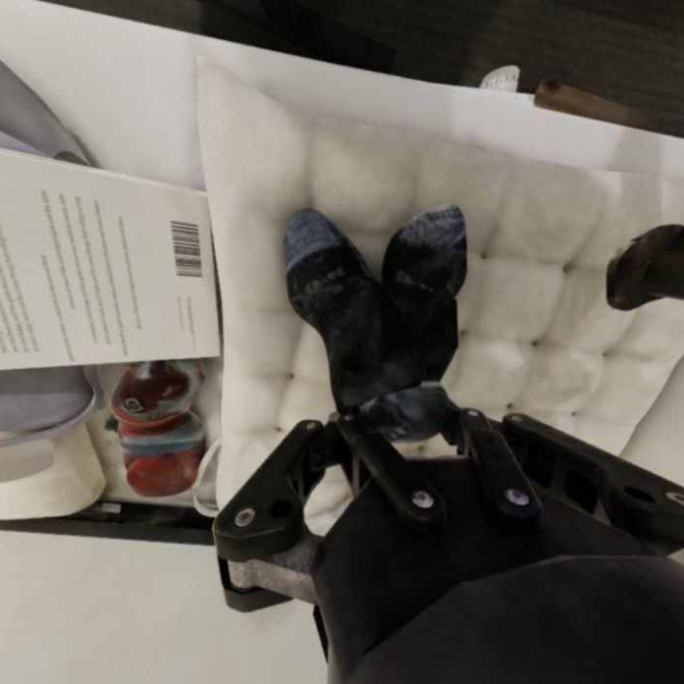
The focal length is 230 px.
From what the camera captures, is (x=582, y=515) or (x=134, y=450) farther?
(x=134, y=450)

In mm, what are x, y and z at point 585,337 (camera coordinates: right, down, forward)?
(201, -5, 178)

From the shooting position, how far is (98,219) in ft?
0.544

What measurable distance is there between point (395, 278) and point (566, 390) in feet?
0.636

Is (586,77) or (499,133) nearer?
(499,133)

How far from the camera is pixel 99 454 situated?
1.028 feet

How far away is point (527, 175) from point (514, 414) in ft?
0.535

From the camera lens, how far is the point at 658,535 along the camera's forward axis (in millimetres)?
57

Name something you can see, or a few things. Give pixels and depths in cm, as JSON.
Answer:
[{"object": "black blue socks", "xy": [382, 346], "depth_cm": 12.3}]

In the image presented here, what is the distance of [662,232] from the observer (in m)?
0.100

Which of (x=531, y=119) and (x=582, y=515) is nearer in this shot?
(x=582, y=515)

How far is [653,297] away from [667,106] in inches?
53.37

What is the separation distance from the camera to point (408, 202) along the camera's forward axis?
6.06 inches

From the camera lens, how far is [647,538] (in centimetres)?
5.8

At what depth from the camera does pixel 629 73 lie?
2.290ft

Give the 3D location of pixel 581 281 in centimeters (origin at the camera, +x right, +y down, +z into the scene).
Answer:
(18.8, -4.8, 16.9)

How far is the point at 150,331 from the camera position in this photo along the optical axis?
0.195 m

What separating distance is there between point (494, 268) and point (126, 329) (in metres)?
0.294
